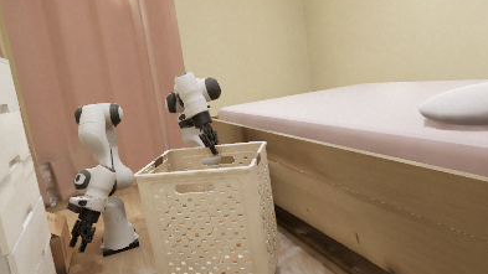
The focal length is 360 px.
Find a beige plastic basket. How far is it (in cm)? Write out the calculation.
Pixel: (173, 253)
Edges: (150, 236), (275, 220)
Apparent span = √((275 − 150)² + (236 − 220)²) = 126 px
Real span ≈ 44.2 cm
Distance = focal length × real span / apparent span = 360 × 44.2 / 126 = 126.3 cm
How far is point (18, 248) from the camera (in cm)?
104.8
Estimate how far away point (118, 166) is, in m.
1.775
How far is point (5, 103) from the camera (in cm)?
126.1
